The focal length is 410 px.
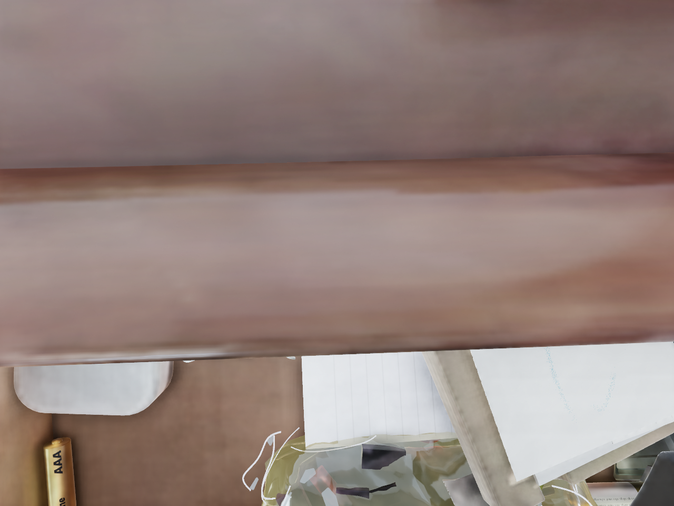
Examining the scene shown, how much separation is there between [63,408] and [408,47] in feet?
0.619

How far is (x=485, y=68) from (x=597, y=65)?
0.93 inches

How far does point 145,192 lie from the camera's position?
68mm

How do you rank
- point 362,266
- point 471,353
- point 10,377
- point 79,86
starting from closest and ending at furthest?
point 362,266
point 79,86
point 471,353
point 10,377

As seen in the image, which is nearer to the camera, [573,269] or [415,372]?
[573,269]

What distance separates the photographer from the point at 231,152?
0.277 feet

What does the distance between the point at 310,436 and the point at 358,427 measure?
22 mm

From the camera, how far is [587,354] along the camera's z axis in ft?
0.514

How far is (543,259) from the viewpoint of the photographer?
6.3 centimetres

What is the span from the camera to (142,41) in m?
0.083

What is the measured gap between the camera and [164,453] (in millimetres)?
200

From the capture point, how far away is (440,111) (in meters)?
0.085

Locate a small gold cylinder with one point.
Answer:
(53, 454)

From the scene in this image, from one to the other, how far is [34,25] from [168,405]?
0.550 feet

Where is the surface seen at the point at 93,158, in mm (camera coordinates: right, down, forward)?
(-49, -19, 83)

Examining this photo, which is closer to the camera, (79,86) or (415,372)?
(79,86)

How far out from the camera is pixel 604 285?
0.204 ft

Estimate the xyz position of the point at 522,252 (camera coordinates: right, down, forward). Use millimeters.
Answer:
(29, 0, 64)
